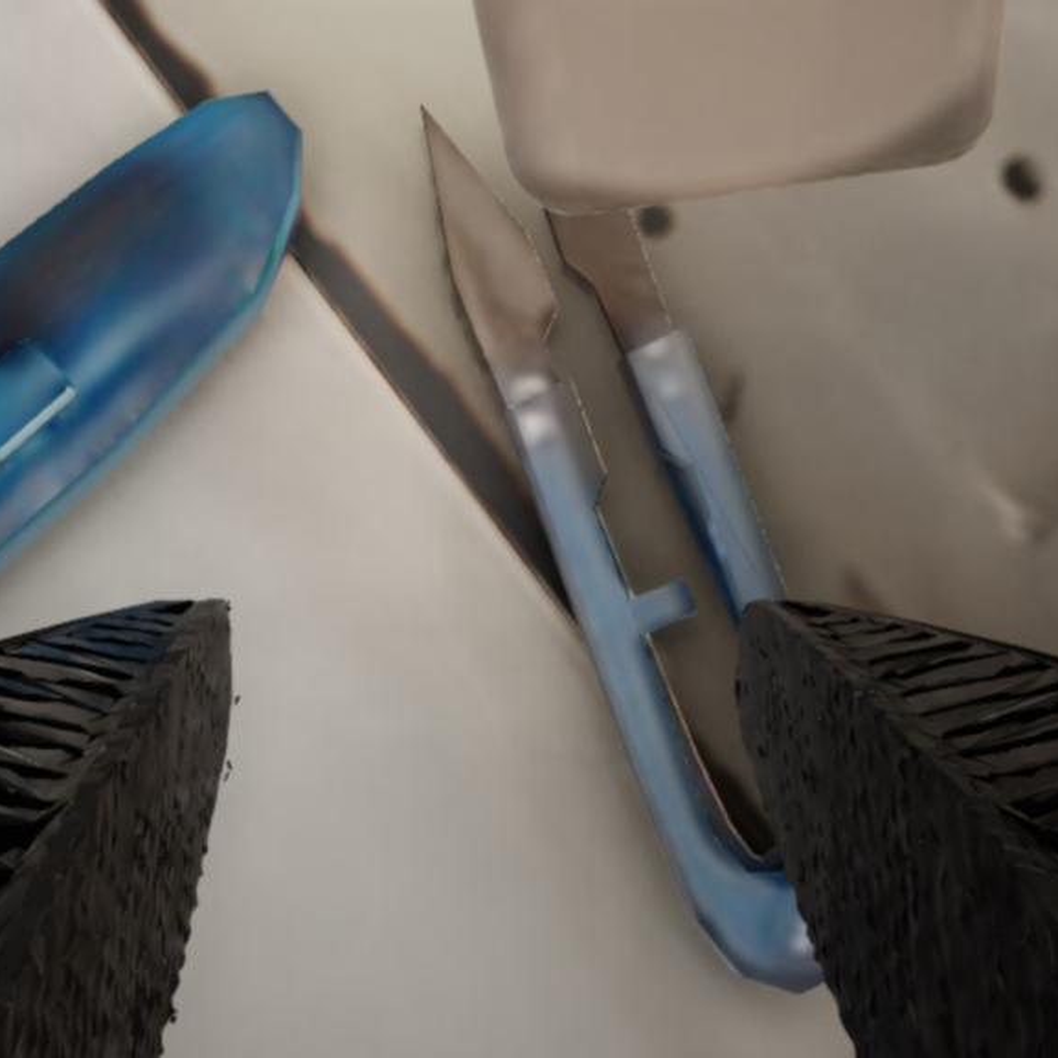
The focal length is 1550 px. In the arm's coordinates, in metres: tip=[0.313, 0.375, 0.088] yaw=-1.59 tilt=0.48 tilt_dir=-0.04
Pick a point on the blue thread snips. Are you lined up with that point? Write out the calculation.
Blue thread snips: pixel (671, 774)
Where the gripper would land: (461, 655)
Error right in the picture ≈ 0.021 m
Error up in the picture ≈ -0.013 m
Picture right, in the arm's axes = (cos(yaw), sin(yaw)) = (cos(-1.59), sin(-1.59)) = (-0.019, -1.000)
Picture up, in the arm's axes = (-sin(yaw), cos(yaw)) = (1.000, -0.019)
Move = error right × picture right + error up × picture up = 0.021 × (-0.019, -1.000) + (-0.013) × (1.000, -0.019) = (-0.013, -0.021) m
Goal = tip + move = (0.313, 0.375) + (-0.013, -0.021) = (0.300, 0.354) m
Length of the move = √((-0.013)² + (-0.021)²) = 0.025 m
Lined up (within 0.02 m)? 0.025 ≥ 0.02, so no
